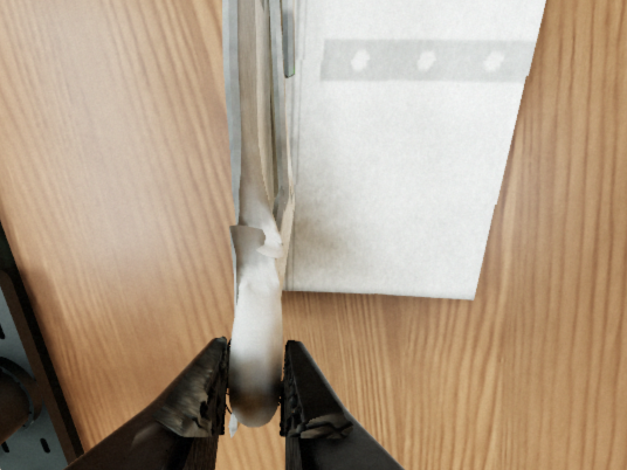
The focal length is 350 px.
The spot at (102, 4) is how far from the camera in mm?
I'd estimate 217 mm.
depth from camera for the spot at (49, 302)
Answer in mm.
Estimated at 258 mm.
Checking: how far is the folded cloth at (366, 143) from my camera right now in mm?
Its depth is about 222 mm.
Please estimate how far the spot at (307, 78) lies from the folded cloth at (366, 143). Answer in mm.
Roughly 51 mm.
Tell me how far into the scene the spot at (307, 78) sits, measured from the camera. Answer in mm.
215 mm.
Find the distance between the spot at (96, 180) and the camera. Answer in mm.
Depth: 238 mm.
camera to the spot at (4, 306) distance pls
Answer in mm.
230 mm from the camera.
